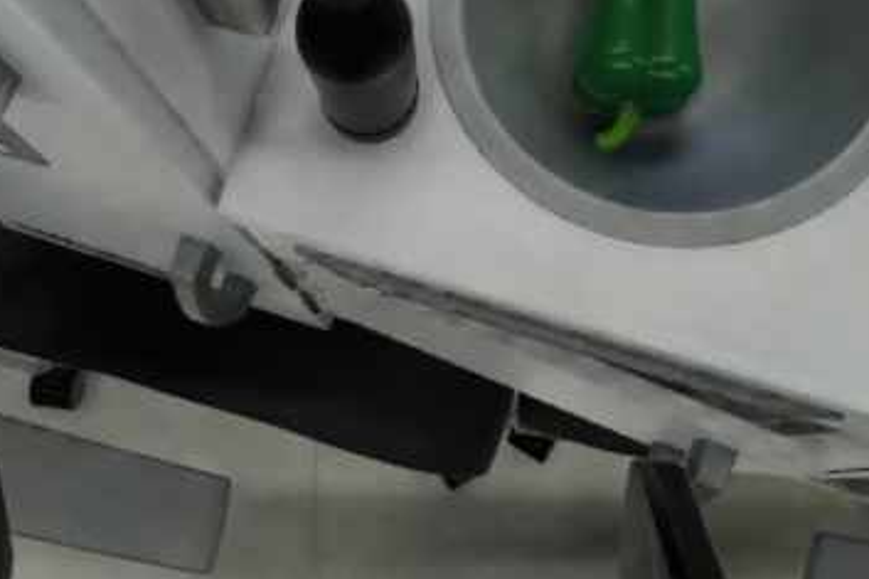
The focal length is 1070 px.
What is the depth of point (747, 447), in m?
0.418
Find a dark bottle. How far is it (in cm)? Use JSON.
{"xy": [348, 40], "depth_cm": 28.0}
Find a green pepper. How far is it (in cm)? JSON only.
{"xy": [656, 28], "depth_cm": 38.2}
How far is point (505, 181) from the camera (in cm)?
34.9
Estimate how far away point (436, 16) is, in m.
0.360
